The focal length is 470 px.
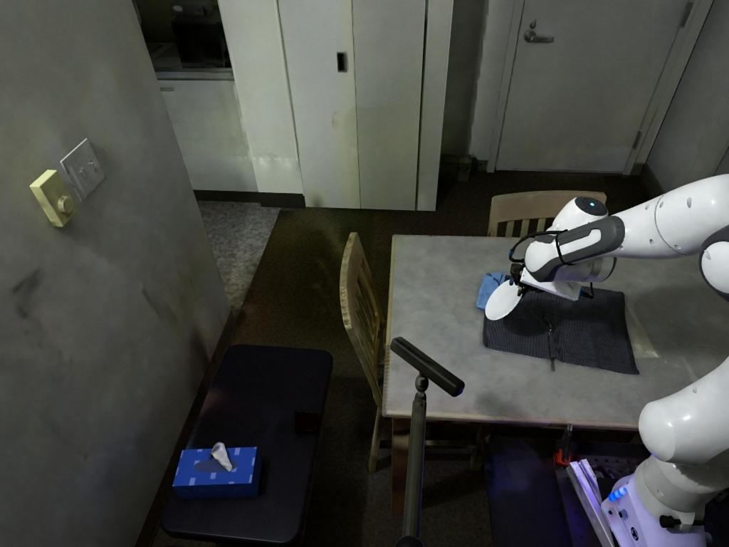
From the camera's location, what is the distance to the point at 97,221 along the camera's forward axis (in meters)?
1.34

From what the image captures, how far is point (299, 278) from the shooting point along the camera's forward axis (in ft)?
8.91

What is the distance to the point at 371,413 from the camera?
2.07 metres

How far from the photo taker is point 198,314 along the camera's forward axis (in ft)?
6.62

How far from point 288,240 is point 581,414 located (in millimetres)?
2121

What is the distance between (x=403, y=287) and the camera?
1.57 metres

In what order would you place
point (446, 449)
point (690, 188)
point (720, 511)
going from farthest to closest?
1. point (446, 449)
2. point (720, 511)
3. point (690, 188)

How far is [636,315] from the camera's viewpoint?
1454 mm

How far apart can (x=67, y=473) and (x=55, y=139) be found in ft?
2.86

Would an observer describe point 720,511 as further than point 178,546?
No

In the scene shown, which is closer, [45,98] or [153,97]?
[45,98]

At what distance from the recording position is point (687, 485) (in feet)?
2.70

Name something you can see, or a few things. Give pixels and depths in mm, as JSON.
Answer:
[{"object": "white plate", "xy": [498, 300], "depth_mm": 1360}, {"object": "chair", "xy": [354, 269], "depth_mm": 1524}]

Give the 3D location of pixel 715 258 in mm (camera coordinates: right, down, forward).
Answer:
(447, -19, 602)

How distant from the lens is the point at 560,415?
1215 millimetres

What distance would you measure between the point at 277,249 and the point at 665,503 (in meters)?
2.38

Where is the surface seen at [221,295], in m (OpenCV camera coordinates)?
(-0.679, 0.103, 2.243)

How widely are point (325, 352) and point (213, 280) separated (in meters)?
0.71
